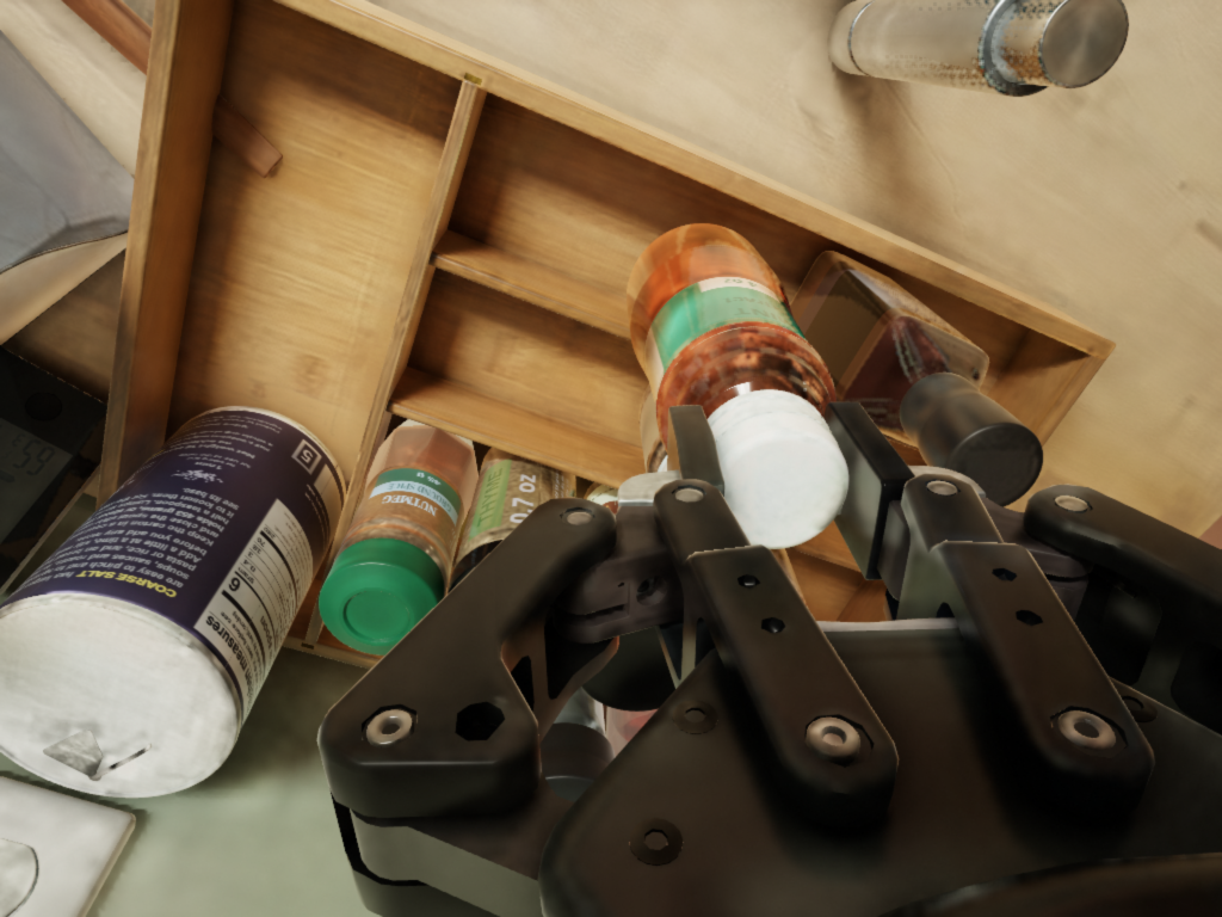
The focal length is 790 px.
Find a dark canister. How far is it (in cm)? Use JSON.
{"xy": [217, 539], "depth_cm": 27.9}
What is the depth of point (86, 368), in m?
0.356
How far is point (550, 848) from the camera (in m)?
0.079
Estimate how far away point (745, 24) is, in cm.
30.1
